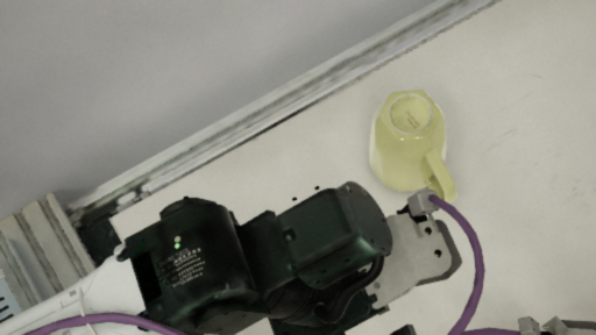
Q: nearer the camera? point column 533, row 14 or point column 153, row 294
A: point column 153, row 294
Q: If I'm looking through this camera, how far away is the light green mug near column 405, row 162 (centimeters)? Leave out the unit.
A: 130
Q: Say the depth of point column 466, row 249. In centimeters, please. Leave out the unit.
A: 134
